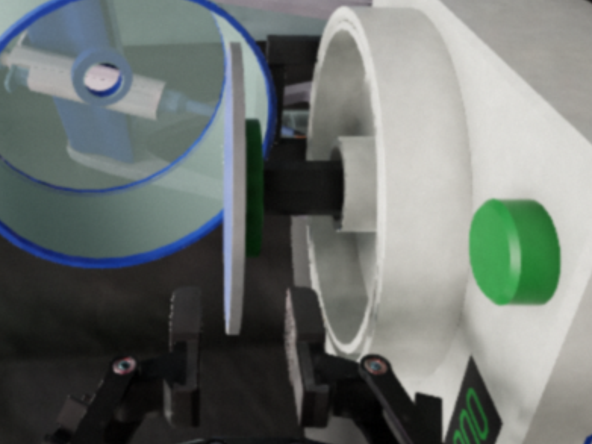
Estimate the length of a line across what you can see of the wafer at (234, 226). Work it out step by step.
Physical span: about 9.8 cm
Endpoints: (234, 42), (234, 334)
Span in the image = 334 - 42 = 292 px
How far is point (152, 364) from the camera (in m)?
0.148
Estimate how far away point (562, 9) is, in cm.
19.9
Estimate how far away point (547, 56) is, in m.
0.164
